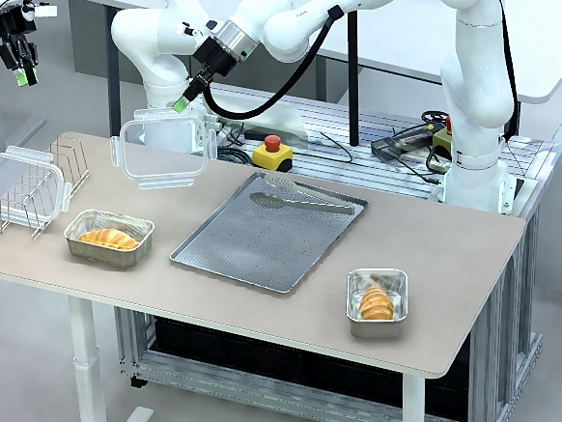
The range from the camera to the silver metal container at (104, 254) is 13.6 feet.
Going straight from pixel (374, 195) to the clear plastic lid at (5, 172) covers 2.8 feet.
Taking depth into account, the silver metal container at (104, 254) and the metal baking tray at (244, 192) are 1.4 feet apart.
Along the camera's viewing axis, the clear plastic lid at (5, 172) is 14.0 feet out.
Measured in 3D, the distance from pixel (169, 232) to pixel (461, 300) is 2.3 feet.
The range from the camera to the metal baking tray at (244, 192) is 14.4 feet.
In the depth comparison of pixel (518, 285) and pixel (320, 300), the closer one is pixel (320, 300).
